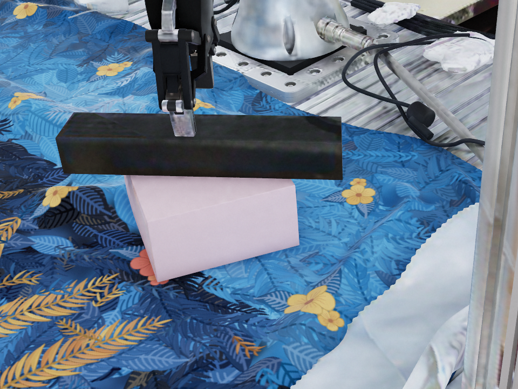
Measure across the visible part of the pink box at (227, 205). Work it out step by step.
True size ≈ 15.7 cm
Edges: (138, 229), (295, 188)
Size in the image = sqrt((295 - 138)^2 + (229 - 188)^2) = 162 px
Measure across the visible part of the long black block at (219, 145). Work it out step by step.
True size ≈ 27.6 cm
Edges: (56, 143), (342, 148)
Size in the image = sqrt((342 - 56)^2 + (148 - 143)^2) = 286 px
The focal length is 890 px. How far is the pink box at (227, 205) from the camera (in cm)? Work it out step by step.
Depth = focal length * true size / size in the image = 890 * 15.7 / 162 = 86.3 cm
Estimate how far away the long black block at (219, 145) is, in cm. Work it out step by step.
Depth = focal length * true size / size in the image = 890 * 27.6 / 286 = 85.9 cm
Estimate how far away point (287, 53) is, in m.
1.153
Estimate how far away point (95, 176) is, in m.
1.007
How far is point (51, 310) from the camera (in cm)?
82.4
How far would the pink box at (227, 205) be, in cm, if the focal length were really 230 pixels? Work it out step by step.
Depth = focal length * true size / size in the image = 230 * 15.7 / 162 = 22.3 cm
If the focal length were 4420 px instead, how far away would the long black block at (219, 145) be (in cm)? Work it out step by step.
Depth = focal length * true size / size in the image = 4420 * 27.6 / 286 = 426.5 cm
